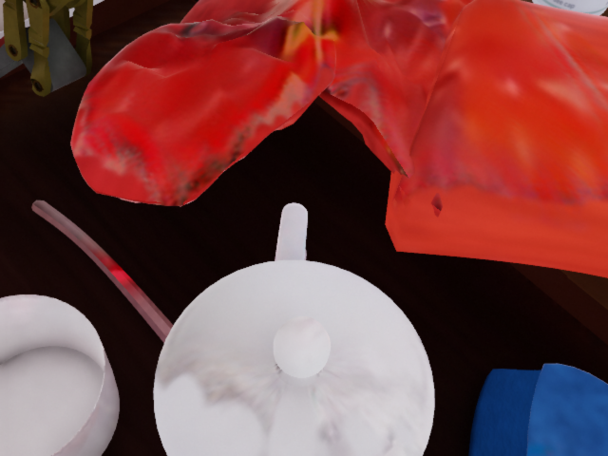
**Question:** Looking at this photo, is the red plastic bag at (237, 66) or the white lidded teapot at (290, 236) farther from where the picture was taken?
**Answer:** Farther: the red plastic bag

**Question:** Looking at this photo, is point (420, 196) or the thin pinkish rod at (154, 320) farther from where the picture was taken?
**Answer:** Farther: the thin pinkish rod at (154, 320)

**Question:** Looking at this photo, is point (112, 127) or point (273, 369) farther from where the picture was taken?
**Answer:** Farther: point (112, 127)

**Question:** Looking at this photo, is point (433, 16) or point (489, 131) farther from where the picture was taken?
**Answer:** Farther: point (433, 16)

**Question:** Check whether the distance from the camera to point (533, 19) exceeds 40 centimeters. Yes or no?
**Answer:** No

